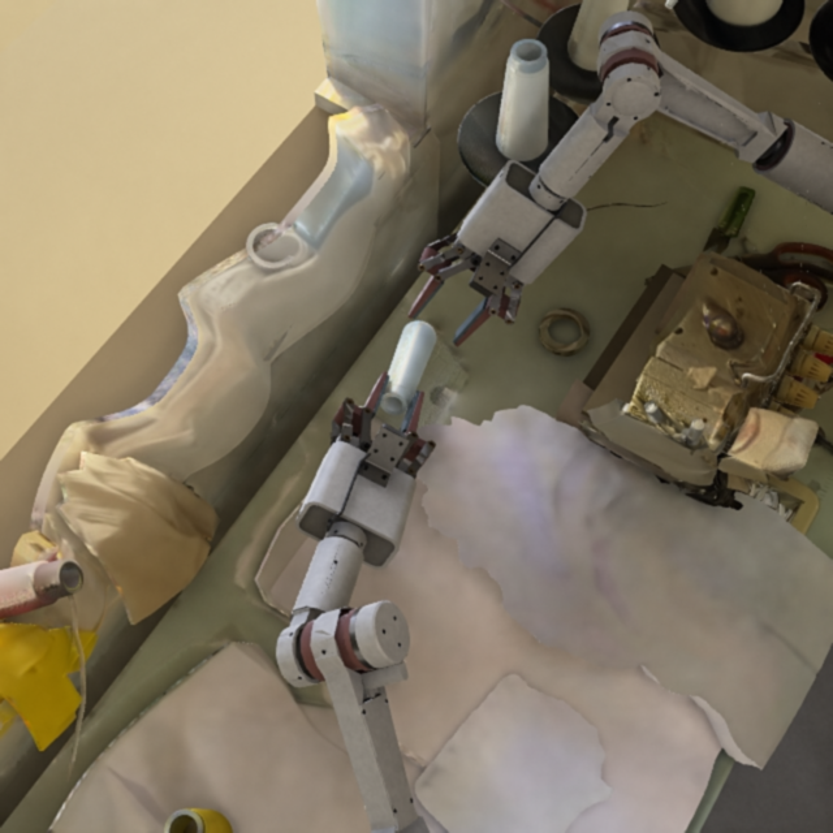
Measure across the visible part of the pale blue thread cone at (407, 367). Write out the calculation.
Physical size ≈ 3.2 cm
Endpoints: (391, 362), (422, 373)
Size in the image = √((422 - 391)² + (373 - 362)²) = 33 px
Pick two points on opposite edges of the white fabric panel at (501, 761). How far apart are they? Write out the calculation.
Physical size ≈ 13.5 cm
Endpoints: (460, 725), (571, 823)
Size in the image = √((571 - 460)² + (823 - 725)²) = 148 px
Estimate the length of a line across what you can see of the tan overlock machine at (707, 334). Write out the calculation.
Physical size ≈ 21.0 cm
Endpoints: (642, 457), (744, 265)
Size in the image = √((744 - 642)² + (457 - 265)²) = 217 px
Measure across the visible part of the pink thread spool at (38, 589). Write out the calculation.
Physical size ≈ 3.8 cm
Endpoints: (31, 563), (44, 606)
Size in the image = √((44 - 31)² + (606 - 563)²) = 45 px
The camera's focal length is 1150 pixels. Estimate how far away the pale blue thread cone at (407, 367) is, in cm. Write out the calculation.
Distance from the camera = focal length × physical size / size in the image = 1150 × 3.2 / 33 = 111.5 cm
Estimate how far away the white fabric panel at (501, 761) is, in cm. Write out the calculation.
Distance from the camera = focal length × physical size / size in the image = 1150 × 13.5 / 148 = 104.9 cm
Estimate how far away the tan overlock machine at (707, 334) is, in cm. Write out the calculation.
Distance from the camera = focal length × physical size / size in the image = 1150 × 21.0 / 217 = 111.3 cm
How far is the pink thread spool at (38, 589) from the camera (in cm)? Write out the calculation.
Distance from the camera = focal length × physical size / size in the image = 1150 × 3.8 / 45 = 97.1 cm
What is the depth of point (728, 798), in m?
1.415
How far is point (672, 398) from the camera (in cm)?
103.2
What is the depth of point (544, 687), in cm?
111.4
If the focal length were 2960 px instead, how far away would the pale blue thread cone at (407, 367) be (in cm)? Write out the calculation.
Distance from the camera = focal length × physical size / size in the image = 2960 × 3.2 / 33 = 287.0 cm
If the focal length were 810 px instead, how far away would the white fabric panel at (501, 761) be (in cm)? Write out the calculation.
Distance from the camera = focal length × physical size / size in the image = 810 × 13.5 / 148 = 73.9 cm
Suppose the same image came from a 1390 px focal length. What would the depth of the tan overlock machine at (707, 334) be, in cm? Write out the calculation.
Distance from the camera = focal length × physical size / size in the image = 1390 × 21.0 / 217 = 134.5 cm
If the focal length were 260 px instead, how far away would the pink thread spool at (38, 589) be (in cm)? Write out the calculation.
Distance from the camera = focal length × physical size / size in the image = 260 × 3.8 / 45 = 22.0 cm
